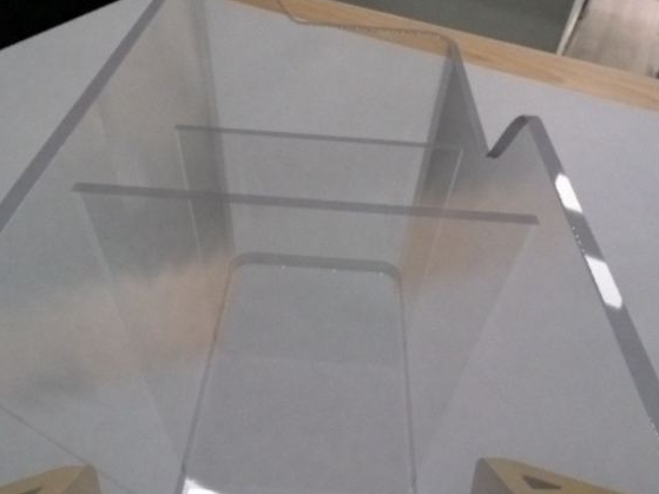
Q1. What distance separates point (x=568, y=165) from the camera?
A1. 24.9cm

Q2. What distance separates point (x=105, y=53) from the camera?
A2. 31.8cm

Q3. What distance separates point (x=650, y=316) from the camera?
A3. 18.0cm

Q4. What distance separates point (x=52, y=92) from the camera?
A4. 28.1cm

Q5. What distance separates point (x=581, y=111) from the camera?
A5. 28.9cm

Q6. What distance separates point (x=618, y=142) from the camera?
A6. 26.7cm

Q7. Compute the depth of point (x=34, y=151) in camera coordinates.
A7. 24.1cm

